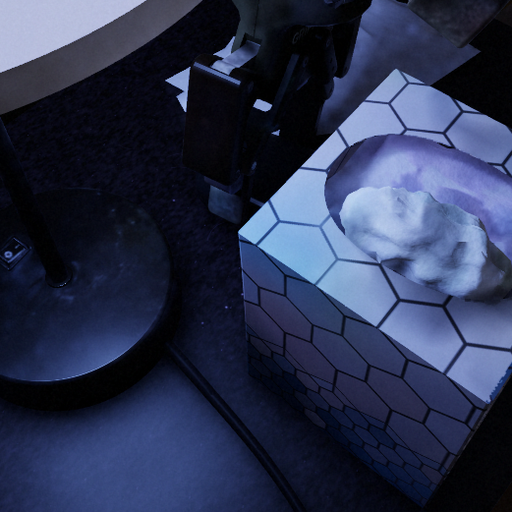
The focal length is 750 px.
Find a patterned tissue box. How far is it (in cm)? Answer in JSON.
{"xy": [360, 291], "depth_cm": 26.6}
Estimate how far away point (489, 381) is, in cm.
24.6
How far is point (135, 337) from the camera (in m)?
0.365
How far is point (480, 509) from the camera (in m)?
0.348
